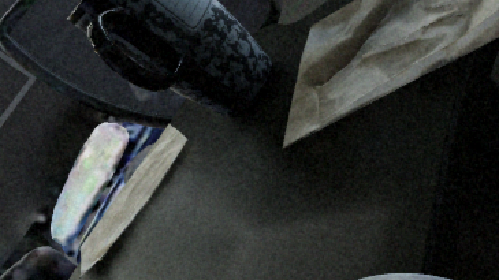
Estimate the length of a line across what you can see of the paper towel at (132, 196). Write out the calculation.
Real size ≈ 16.5 cm
Edge pixels: (80, 269), (180, 132)
Size in pixels = sqrt((180 - 80)^2 + (269 - 132)^2) = 170 px
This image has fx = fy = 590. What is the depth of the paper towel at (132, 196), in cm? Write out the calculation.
Distance = focal length * real size / size in pixels = 590 * 16.5 / 170 = 57.3 cm
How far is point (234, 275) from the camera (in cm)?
33.6
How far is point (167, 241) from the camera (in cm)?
44.9
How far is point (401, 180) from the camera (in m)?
0.267
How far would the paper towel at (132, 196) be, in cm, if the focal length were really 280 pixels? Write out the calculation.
Distance = focal length * real size / size in pixels = 280 * 16.5 / 170 = 27.2 cm
